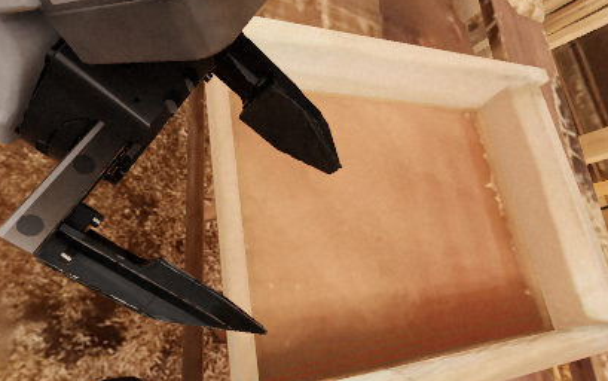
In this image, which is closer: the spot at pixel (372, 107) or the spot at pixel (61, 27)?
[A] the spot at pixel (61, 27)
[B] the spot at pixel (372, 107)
A
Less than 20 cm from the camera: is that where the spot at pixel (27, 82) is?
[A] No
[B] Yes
B
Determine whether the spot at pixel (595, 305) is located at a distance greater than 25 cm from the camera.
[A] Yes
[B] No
A
